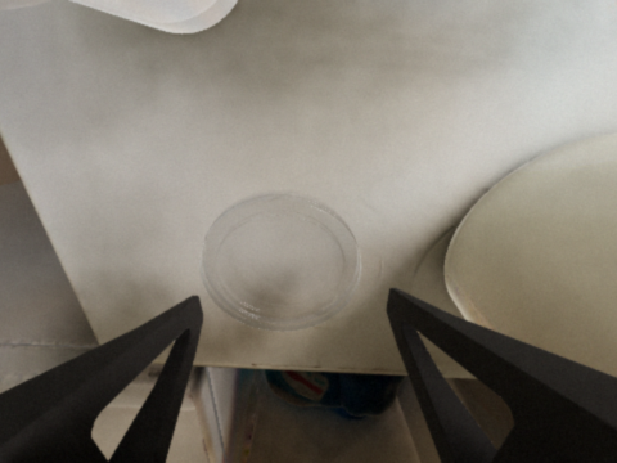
**Question:** Farther one, the clear plastic lid near (271, 251) or the spot at pixel (174, 417)? Return JSON.
**Answer:** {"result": "clear plastic lid near (271, 251)"}

**Question:** From this vantage point, how far off is the spot at pixel (302, 12)? I need it in inches. Return JSON.
**Answer:** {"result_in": 4.9}

**Question:** Estimate the distance from the camera to the spot at pixel (115, 72). I need it in inches. Return JSON.
**Answer:** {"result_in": 5.0}

